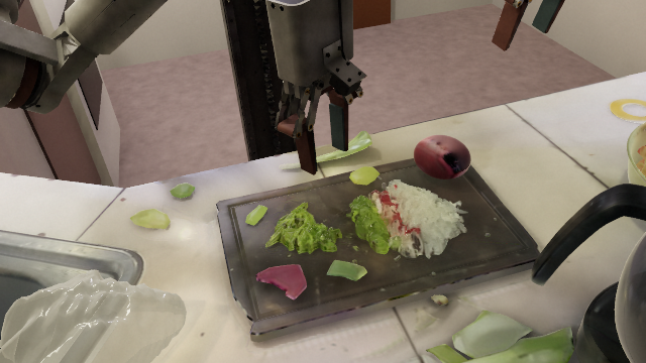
what is distance of the glass coffee jug at [625, 194] to the camera 37.1 centimeters
If I'm looking through this camera, how far away is pixel [399, 228]? 57.8 centimeters
Depth to pixel [303, 285], please. 52.1 centimeters
